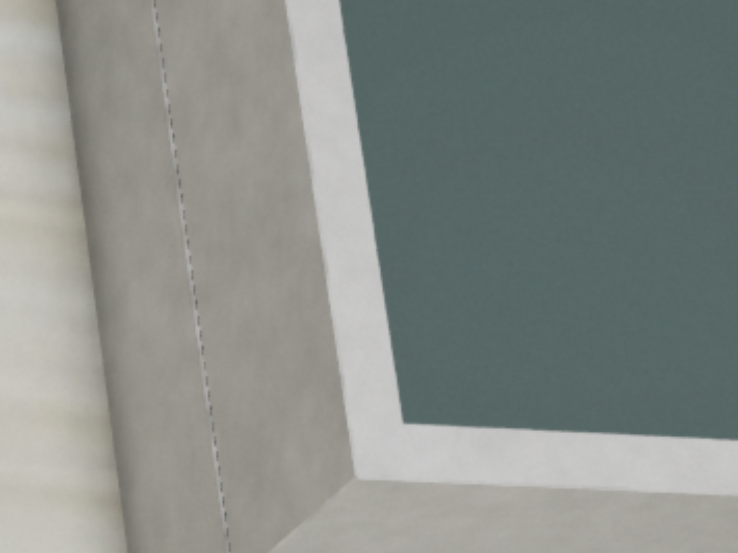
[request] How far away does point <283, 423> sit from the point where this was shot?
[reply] roughly 0.631 meters
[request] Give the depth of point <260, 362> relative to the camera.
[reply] roughly 0.637 meters
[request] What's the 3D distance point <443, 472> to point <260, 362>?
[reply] roughly 0.030 meters
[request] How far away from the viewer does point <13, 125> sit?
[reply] roughly 0.686 meters
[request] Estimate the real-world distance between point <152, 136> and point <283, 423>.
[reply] roughly 0.052 meters
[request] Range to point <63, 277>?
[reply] roughly 0.680 meters
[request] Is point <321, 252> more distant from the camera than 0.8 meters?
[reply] no
